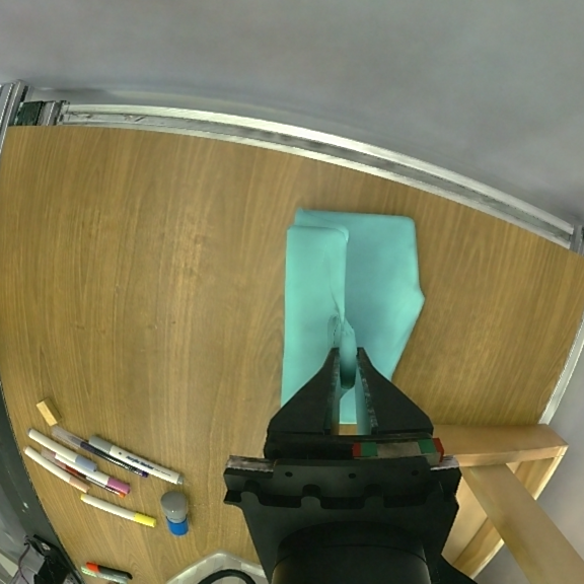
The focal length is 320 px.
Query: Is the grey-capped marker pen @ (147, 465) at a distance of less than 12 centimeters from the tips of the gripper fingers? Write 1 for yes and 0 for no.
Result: 0
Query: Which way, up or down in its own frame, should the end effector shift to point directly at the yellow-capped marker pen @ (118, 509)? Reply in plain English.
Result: To aim directly at the yellow-capped marker pen @ (118, 509), the end effector must shift, in its own frame, down.
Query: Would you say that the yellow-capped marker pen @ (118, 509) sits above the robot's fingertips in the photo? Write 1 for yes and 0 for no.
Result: 0.
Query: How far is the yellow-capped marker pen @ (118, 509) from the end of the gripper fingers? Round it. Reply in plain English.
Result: From the end effector fingertips to the yellow-capped marker pen @ (118, 509) it is 41 centimeters.
